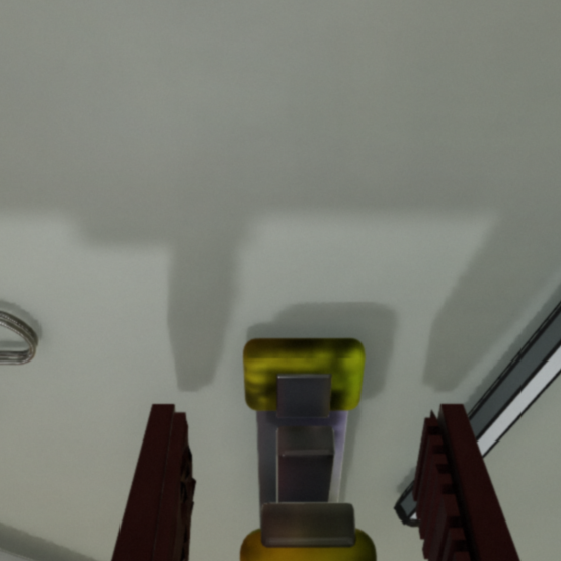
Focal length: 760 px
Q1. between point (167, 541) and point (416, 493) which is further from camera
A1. point (416, 493)

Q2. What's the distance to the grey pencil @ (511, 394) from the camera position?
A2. 14.0 centimetres

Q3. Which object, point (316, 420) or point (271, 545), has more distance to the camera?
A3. point (316, 420)

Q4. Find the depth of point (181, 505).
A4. 12.1 centimetres

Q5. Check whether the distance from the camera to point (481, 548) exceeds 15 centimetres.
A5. no

